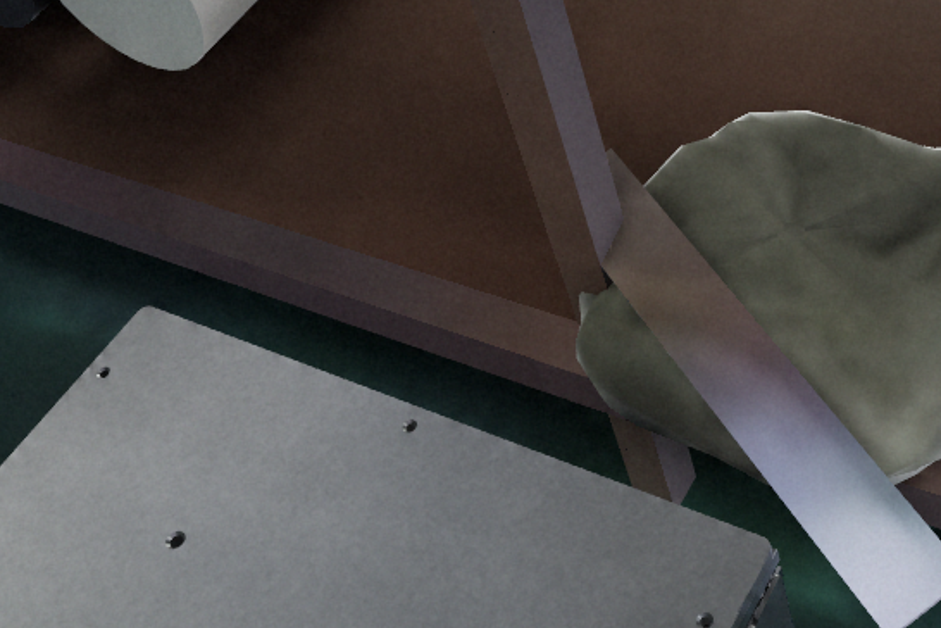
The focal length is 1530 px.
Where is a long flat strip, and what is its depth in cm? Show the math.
Location: (781, 451)
Endpoints: (720, 420), (790, 362)
Size in pixels = √((790 − 720)² + (420 − 362)²) = 91 px
Real size ≈ 6.1 cm
Depth = focal length × real size / size in pixels = 1530 × 6.1 / 91 = 102.6 cm
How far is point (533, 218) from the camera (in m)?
1.338
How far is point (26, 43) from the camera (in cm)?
167.4
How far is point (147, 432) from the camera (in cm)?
101.4
